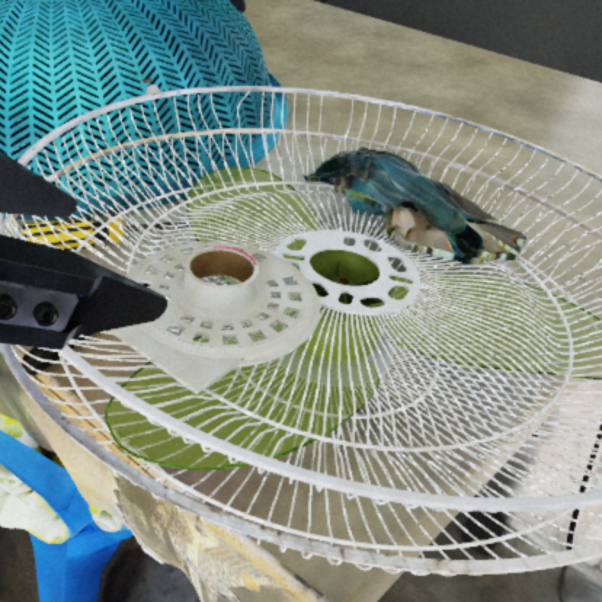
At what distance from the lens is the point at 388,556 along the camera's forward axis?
0.250 metres

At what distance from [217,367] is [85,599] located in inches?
23.53

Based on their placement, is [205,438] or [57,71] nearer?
[205,438]

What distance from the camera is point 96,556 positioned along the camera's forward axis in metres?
0.737

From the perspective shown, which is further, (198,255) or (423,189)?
(423,189)

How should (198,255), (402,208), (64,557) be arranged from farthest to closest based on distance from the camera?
(64,557), (402,208), (198,255)

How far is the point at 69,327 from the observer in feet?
0.501

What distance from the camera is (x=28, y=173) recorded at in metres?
0.201

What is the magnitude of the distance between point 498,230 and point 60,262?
410 millimetres

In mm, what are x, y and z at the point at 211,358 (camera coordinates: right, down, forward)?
(-46, 30, 339)

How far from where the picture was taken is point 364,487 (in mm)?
238

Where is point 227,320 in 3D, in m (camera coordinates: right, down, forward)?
(-0.041, 0.011, 0.361)

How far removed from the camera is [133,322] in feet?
0.571

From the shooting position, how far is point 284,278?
40.1 centimetres

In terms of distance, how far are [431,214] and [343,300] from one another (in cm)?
10.3

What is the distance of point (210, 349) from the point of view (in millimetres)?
341

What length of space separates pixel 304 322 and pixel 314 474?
5.61 inches
